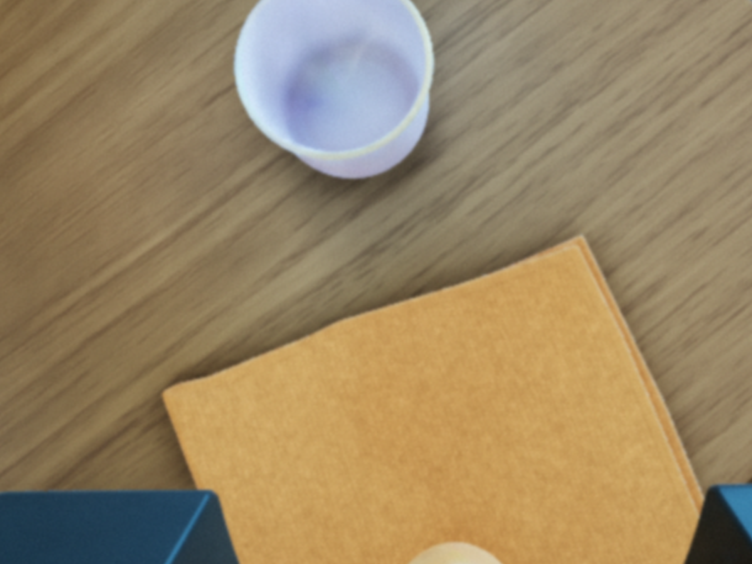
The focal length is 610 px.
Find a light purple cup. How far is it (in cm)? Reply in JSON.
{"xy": [296, 59], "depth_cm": 19.6}
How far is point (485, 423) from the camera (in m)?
0.188
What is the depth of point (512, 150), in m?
0.204
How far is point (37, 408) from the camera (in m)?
0.196
